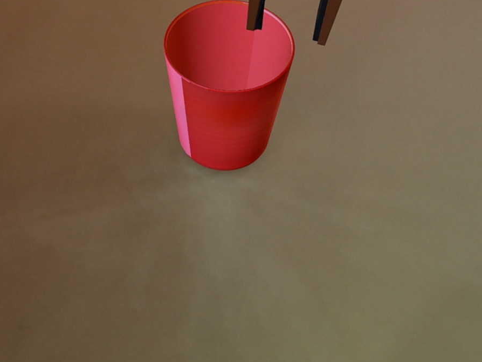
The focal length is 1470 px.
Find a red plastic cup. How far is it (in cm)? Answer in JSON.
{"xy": [208, 93], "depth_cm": 82.5}
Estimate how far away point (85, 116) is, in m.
0.920
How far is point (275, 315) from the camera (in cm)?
82.7
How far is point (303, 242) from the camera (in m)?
0.861
